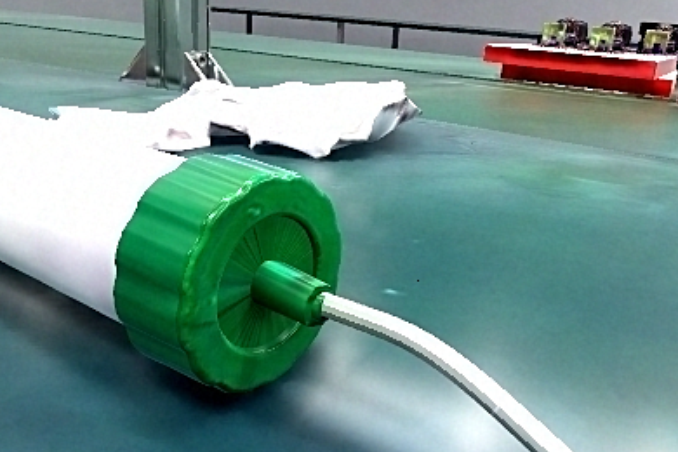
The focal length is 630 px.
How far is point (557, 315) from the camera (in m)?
0.182
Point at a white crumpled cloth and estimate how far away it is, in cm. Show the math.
Pixel: (350, 122)
Edges: (55, 117), (408, 120)
Apparent size = √((408 − 55)² + (120 − 117)²) = 353 px
Physical size ≈ 19.9 cm
Distance from the camera = focal length × physical size ÷ apparent size = 630 × 19.9 ÷ 353 = 35.5 cm
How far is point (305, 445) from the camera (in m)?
0.121
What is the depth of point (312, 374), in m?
0.144
